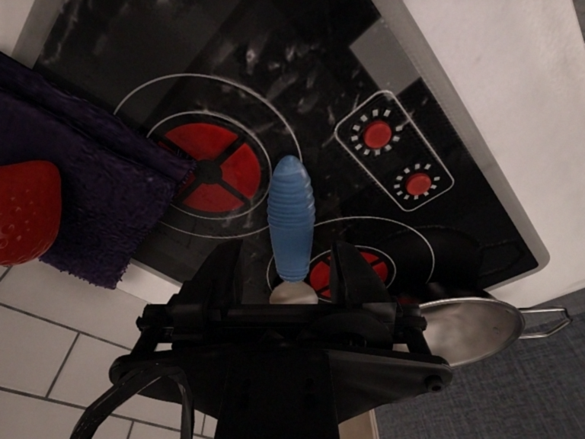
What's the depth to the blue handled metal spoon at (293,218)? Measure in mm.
152 mm

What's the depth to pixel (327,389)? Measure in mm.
81 mm

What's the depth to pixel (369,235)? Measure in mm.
185 mm

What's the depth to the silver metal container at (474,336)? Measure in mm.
235 mm

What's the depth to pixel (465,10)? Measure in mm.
114 mm

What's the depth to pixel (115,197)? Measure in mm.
146 mm

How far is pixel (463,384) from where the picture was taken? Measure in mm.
319 mm

